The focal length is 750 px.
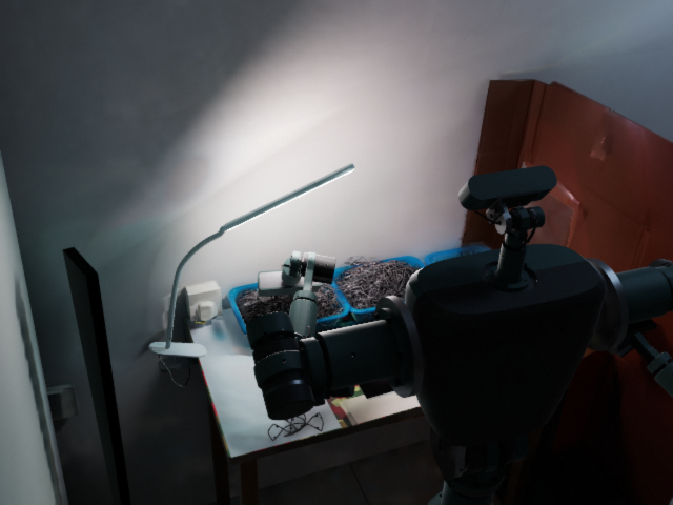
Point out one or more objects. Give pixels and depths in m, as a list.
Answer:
- blue basket [241,289]: 2.004 m
- white desk lamp [187,356]: 1.850 m

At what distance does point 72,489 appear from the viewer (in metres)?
2.146

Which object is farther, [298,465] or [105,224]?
[298,465]

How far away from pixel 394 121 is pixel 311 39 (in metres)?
0.326

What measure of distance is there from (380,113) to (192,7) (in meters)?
0.544

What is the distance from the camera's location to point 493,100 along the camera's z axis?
6.564 feet

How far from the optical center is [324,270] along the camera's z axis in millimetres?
1652

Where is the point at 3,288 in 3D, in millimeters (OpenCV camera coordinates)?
(-536, 58, 1210)

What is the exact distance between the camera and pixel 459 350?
1169mm

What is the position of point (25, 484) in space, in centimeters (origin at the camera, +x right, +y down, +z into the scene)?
(-47.3, 35.3, 114.2)

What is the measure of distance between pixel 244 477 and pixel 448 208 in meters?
0.939

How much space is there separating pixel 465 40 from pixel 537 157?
1.291 ft

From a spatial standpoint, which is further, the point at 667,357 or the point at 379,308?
the point at 667,357

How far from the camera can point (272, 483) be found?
96.57 inches

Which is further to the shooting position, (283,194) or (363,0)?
(283,194)

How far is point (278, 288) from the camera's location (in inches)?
70.48

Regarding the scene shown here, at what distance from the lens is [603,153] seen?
6.023 ft

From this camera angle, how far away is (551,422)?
204.9 centimetres
